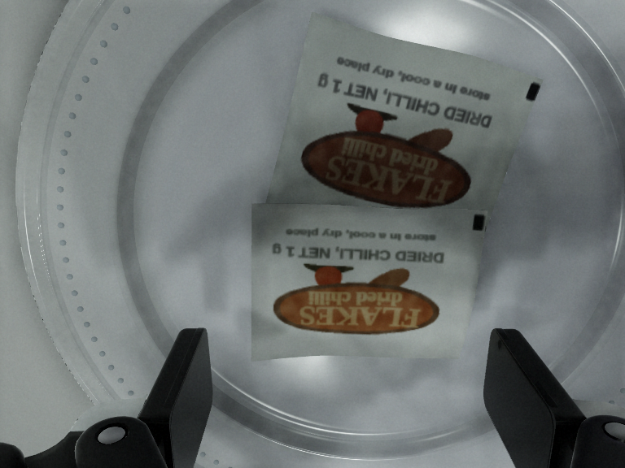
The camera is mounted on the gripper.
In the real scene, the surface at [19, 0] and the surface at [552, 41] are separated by 0.134 meters, point to point.
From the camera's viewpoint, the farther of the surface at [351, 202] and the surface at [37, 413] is the surface at [37, 413].
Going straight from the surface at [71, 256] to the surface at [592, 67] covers 0.143 meters.
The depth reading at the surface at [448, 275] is 0.148 meters.
